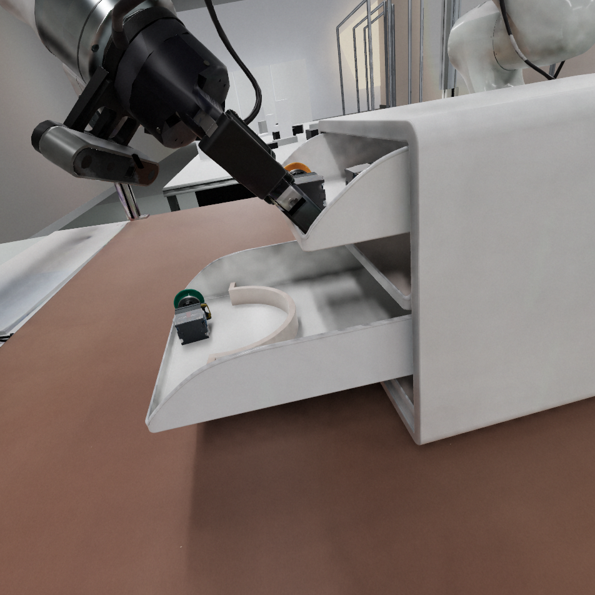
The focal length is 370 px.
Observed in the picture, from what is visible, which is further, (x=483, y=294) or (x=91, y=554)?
(x=91, y=554)

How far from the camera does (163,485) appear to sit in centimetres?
37.9

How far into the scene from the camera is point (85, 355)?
616 millimetres

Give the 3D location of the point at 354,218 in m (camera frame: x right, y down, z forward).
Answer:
(0.041, -0.056, 0.262)

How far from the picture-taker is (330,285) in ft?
1.709

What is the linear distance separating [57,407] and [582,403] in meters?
0.646

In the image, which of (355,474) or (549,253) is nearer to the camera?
(549,253)

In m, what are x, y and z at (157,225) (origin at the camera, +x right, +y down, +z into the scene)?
(-0.482, -0.248, 1.265)

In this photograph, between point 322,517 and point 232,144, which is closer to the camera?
point 232,144

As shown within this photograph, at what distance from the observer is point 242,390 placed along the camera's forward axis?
31.0 cm

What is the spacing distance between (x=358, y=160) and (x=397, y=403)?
0.311 metres

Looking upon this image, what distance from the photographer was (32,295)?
2.940 feet

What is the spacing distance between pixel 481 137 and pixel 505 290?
12.0cm

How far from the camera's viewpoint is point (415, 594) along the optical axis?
269 millimetres

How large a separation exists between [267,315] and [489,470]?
11.18 inches

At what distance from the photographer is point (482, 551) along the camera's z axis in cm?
28.7

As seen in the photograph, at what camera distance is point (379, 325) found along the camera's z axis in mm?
303
